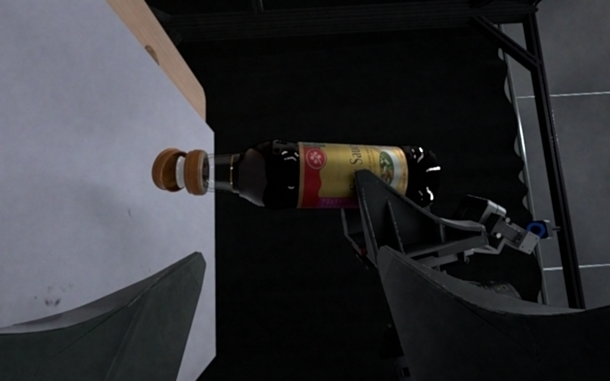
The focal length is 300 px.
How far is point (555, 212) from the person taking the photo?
1.27 metres

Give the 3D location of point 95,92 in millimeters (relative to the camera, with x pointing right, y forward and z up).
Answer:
(-211, 299, 99)

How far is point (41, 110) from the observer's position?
0.769 ft

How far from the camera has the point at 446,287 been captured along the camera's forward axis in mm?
89

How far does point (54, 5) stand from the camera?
0.831 feet

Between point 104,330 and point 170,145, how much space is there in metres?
0.43

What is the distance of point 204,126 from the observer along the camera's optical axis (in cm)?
63.9

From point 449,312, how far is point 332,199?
0.591 ft

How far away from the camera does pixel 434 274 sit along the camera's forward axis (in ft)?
0.33

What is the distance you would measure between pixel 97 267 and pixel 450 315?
319 millimetres

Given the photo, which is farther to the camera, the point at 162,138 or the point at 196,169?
the point at 162,138

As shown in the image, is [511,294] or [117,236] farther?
[117,236]

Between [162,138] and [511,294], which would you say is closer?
[511,294]

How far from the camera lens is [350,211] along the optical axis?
1.076 feet

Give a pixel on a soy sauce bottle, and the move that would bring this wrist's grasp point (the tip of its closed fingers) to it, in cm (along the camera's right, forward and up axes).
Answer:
(302, 178), offset (0.5, 10.7, 3.7)

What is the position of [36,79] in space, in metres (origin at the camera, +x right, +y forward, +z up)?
(-0.210, 0.231, 0.087)

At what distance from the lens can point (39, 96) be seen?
0.23 meters

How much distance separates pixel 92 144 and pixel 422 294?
0.32 metres
